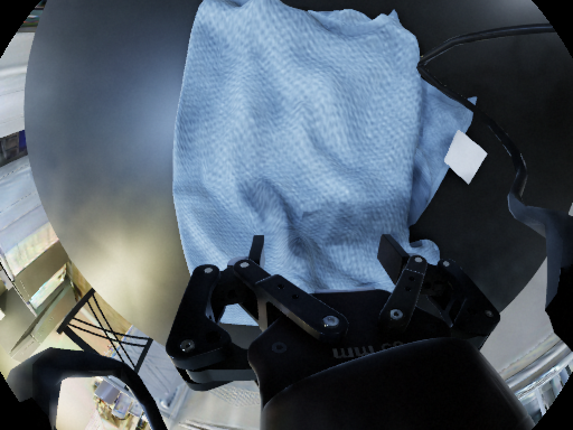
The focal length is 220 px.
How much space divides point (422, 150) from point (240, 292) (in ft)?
0.575

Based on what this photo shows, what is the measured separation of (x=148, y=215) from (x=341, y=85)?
267mm

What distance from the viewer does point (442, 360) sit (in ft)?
0.103

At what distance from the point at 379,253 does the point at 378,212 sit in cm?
3.3

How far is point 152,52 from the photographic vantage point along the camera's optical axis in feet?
0.530

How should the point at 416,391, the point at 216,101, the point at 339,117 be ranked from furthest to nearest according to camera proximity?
1. the point at 216,101
2. the point at 339,117
3. the point at 416,391

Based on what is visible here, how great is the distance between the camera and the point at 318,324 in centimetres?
7.0

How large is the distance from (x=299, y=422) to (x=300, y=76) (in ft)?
0.561

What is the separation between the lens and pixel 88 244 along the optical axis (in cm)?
33.0

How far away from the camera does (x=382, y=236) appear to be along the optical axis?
0.510ft

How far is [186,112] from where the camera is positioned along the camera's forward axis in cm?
16.3

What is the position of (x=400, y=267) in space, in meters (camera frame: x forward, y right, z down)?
(0.125, 0.070, 0.032)

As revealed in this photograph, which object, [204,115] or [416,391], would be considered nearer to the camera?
[416,391]

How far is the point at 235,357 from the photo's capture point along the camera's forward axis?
69 millimetres

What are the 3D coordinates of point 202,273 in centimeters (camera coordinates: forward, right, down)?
(10.3, -4.2, 2.9)

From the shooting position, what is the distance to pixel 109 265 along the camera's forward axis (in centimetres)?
34.1

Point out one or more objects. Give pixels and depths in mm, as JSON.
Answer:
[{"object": "black chair", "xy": [76, 338], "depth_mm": 606}]
